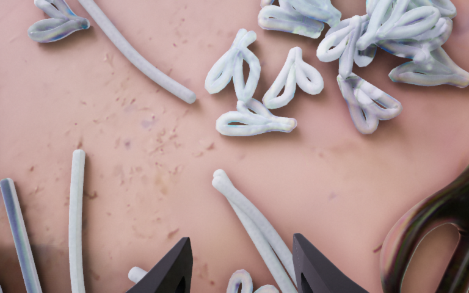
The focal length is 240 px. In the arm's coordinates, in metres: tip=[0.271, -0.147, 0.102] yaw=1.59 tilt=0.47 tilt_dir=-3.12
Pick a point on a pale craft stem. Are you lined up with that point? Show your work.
Pale craft stem: pixel (14, 209)
Where the gripper would land: (241, 223)
Error right in the picture ≈ -0.134 m
Error up in the picture ≈ 0.014 m
Picture right, in the arm's axes = (cos(yaw), sin(yaw)) = (cos(1.59), sin(1.59)) = (-0.019, 1.000)
Picture up, in the arm's axes = (-sin(yaw), cos(yaw)) = (-1.000, -0.019)
Move = error right · picture right + error up · picture up = -0.134 · (-0.019, 1.000) + 0.014 · (-1.000, -0.019) = (-0.011, -0.134) m
Target = tip + move = (0.271, -0.147) + (-0.011, -0.134) = (0.260, -0.281) m
Length of the move = √((-0.011)² + (-0.134)²) = 0.134 m
Lined up (within 0.02 m)? 0.134 ≥ 0.02, so no
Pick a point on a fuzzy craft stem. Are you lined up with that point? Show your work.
Fuzzy craft stem: pixel (156, 74)
Where the gripper would land: (241, 223)
Error right in the picture ≈ -0.047 m
Error up in the picture ≈ 0.090 m
Picture right, in the arm's axes = (cos(yaw), sin(yaw)) = (cos(1.59), sin(1.59)) = (-0.019, 1.000)
Picture up, in the arm's axes = (-sin(yaw), cos(yaw)) = (-1.000, -0.019)
Move = error right · picture right + error up · picture up = -0.047 · (-0.019, 1.000) + 0.090 · (-1.000, -0.019) = (-0.089, -0.049) m
Target = tip + move = (0.271, -0.147) + (-0.089, -0.049) = (0.182, -0.196) m
Length of the move = √((-0.089)² + (-0.049)²) = 0.102 m
Lined up (within 0.02 m)? 0.102 ≥ 0.02, so no
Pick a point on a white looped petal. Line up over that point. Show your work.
White looped petal: pixel (258, 119)
Where the gripper would land: (241, 223)
Error right in the picture ≈ 0.012 m
Error up in the picture ≈ 0.060 m
Picture right, in the arm's axes = (cos(yaw), sin(yaw)) = (cos(1.59), sin(1.59)) = (-0.019, 1.000)
Picture up, in the arm's axes = (-sin(yaw), cos(yaw)) = (-1.000, -0.019)
Move = error right · picture right + error up · picture up = 0.012 · (-0.019, 1.000) + 0.060 · (-1.000, -0.019) = (-0.060, 0.011) m
Target = tip + move = (0.271, -0.147) + (-0.060, 0.011) = (0.211, -0.136) m
Length of the move = √((-0.060)² + 0.011²) = 0.061 m
Lined up before the move (within 0.02 m)? 0.061 ≥ 0.02, so no
